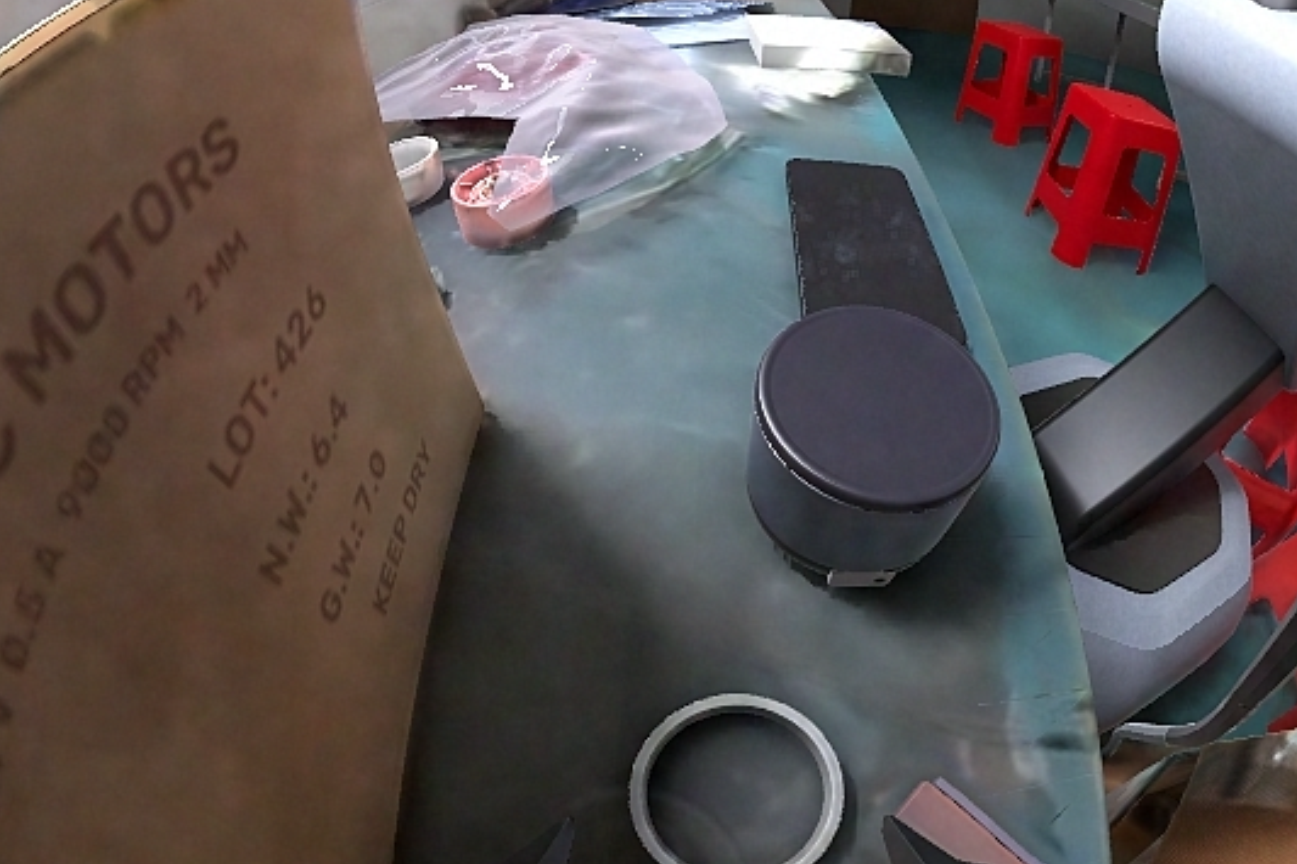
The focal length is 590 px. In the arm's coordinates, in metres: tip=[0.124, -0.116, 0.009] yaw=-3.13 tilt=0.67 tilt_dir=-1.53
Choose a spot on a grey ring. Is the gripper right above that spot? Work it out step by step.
Grey ring: pixel (833, 784)
Going straight down, the gripper lands at: (730, 828)
Offset right in the image ~ 0.027 m
Offset up in the image ~ 0.011 m
Image right, in the arm's axes = (cos(yaw), sin(yaw)) = (cos(-3.13), sin(-3.13)) = (-1.000, -0.012)
Image up, in the arm's axes = (-sin(yaw), cos(yaw)) = (0.012, -1.000)
Move = offset right * image right + offset up * image up = 0.027 * (-1.000, -0.012) + 0.011 * (0.012, -1.000) = (-0.027, -0.011) m
Target = tip + move = (0.124, -0.116) + (-0.027, -0.011) = (0.097, -0.127) m
Distance to move = sqrt((-0.027)**2 + (-0.011)**2) = 0.029 m
Lined up (within 0.02 m)? 0.029 >= 0.02, so no
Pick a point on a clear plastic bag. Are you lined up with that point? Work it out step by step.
Clear plastic bag: pixel (577, 115)
Going straight down, the gripper lands at: (730, 828)
Offset right in the image ~ -0.074 m
Offset up in the image ~ 0.292 m
Image right, in the arm's axes = (cos(yaw), sin(yaw)) = (cos(-3.13), sin(-3.13)) = (-1.000, -0.012)
Image up, in the arm's axes = (-sin(yaw), cos(yaw)) = (0.012, -1.000)
Move = offset right * image right + offset up * image up = -0.074 * (-1.000, -0.012) + 0.292 * (0.012, -1.000) = (0.078, -0.291) m
Target = tip + move = (0.124, -0.116) + (0.078, -0.291) = (0.202, -0.407) m
Distance to move = sqrt(0.078**2 + (-0.291)**2) = 0.301 m
Lined up (within 0.02 m)? 0.301 >= 0.02, so no
